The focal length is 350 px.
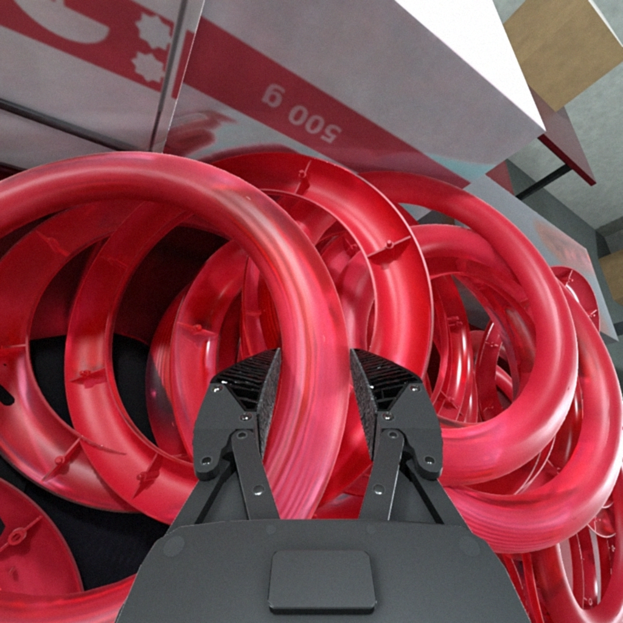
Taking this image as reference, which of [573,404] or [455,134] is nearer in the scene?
[455,134]

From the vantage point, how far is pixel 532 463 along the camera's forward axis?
35.2 cm

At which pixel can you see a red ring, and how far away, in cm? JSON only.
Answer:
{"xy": [293, 283], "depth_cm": 20.5}

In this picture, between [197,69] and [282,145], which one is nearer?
[197,69]

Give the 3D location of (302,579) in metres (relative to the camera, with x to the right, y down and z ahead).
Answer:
(-0.002, 0.054, 0.071)

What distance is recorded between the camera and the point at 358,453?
0.23 metres

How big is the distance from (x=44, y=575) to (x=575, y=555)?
663 millimetres

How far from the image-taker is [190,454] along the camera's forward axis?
0.26m

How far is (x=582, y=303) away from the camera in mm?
624

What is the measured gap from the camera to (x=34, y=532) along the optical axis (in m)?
0.25

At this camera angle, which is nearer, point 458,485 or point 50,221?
point 458,485

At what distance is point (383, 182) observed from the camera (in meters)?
0.35

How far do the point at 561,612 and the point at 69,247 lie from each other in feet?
2.13

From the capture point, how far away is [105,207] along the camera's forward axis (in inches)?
13.96

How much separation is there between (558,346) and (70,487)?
41.8cm

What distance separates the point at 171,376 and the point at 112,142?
0.755ft

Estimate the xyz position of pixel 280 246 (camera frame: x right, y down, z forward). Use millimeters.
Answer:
(-19, -40, 213)

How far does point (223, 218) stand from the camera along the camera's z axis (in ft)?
0.74
